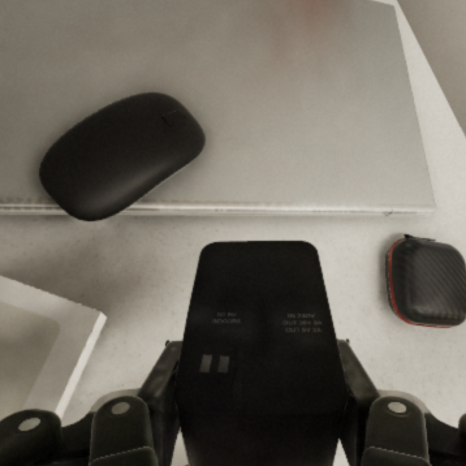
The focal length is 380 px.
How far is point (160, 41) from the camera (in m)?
0.300
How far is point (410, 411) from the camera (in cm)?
8.8
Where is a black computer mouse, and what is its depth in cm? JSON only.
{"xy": [115, 160], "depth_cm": 23.3}
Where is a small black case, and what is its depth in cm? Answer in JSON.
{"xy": [432, 298], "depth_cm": 31.1}
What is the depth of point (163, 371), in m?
0.112
